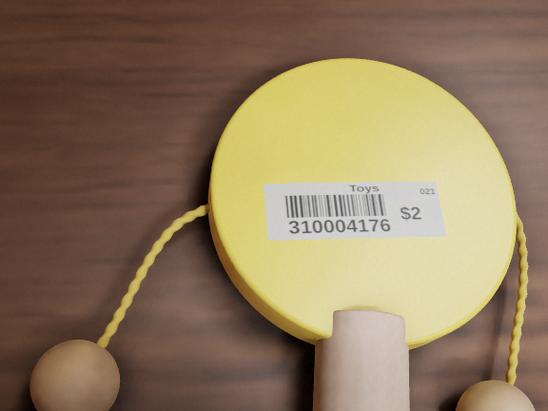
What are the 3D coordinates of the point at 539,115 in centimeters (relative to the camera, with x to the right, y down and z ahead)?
(5.0, -1.7, 12.6)

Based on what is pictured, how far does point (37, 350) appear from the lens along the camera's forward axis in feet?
0.33

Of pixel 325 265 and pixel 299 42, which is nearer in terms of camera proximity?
pixel 325 265

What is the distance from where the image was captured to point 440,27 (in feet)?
0.42

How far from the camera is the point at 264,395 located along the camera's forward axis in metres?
0.10

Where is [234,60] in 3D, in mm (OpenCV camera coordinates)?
(-7, -26, 121)

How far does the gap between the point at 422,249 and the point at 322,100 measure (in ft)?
0.10

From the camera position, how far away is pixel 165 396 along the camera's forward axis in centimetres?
10.2

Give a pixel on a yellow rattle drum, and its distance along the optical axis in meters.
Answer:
[366,215], 0.104 meters

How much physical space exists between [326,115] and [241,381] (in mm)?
44

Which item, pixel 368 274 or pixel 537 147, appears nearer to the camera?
pixel 368 274

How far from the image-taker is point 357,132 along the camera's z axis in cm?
10.9

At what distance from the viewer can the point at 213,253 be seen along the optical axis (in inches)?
4.33

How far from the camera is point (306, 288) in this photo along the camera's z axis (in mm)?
99

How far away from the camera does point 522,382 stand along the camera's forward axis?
0.11m

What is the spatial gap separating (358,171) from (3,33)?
0.07 meters

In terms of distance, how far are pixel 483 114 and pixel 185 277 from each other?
0.06m
